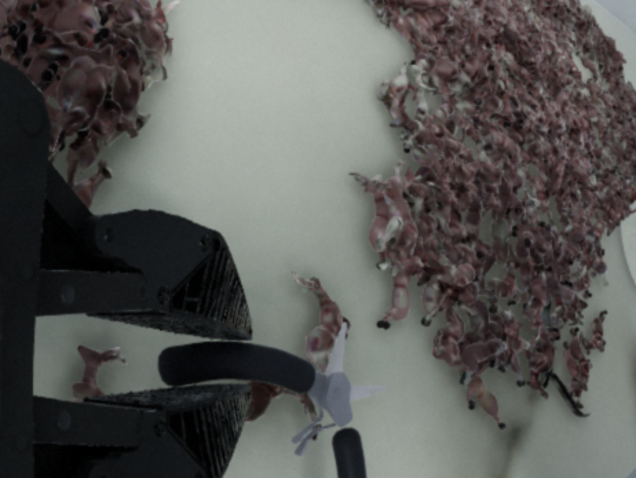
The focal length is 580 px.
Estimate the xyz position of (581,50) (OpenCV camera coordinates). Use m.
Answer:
(0.303, -0.234, 0.619)

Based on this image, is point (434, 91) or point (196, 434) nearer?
point (196, 434)

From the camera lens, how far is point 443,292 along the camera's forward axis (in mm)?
333

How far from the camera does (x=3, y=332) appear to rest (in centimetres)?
7.2

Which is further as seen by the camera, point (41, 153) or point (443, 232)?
point (443, 232)

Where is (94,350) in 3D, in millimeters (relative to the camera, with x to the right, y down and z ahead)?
(-86, 39, 206)

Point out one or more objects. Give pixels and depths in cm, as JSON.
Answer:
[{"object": "black handled pliers", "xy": [262, 360], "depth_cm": 19.6}]

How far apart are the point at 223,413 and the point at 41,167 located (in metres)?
0.103

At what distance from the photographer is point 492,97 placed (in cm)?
41.7

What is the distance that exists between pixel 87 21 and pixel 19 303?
166mm

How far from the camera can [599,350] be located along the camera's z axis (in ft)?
1.508

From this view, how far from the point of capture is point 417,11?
0.392 m

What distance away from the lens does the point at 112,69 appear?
0.732 ft

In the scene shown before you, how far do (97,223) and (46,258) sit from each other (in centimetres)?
1.3

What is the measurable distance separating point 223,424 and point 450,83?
12.66 inches

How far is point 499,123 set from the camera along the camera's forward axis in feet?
1.414

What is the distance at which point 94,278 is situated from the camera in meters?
0.111

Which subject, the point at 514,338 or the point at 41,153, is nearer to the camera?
the point at 41,153
